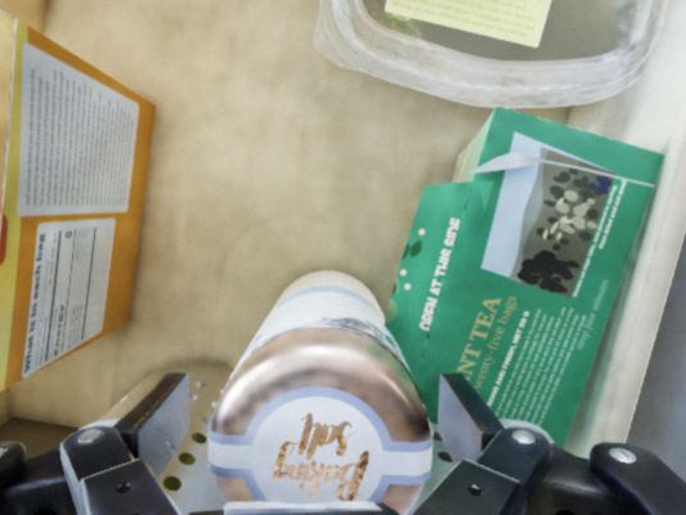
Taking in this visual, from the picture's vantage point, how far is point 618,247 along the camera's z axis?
0.166m

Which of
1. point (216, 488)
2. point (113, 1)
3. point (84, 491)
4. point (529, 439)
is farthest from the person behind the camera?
point (113, 1)

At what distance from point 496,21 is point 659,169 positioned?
89 millimetres

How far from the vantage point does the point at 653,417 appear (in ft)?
0.613

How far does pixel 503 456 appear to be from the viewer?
88 millimetres

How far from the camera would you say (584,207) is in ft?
0.531

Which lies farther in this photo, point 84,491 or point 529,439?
point 529,439

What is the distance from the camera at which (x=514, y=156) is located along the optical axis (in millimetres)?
152

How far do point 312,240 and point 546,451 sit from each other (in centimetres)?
17.6

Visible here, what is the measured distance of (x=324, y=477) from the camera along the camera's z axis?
0.113 metres

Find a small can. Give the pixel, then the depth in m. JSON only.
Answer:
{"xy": [340, 448], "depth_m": 0.112}

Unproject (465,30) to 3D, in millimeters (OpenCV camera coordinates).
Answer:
(51, -96, 174)

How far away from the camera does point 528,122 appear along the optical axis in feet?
0.509

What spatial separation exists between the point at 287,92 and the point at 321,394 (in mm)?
185

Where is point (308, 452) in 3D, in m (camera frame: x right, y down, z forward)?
(-0.010, 0.054, 0.112)

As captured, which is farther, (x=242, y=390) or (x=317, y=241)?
(x=317, y=241)

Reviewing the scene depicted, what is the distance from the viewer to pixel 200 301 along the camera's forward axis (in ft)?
0.815

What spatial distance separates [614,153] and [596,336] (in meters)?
0.073
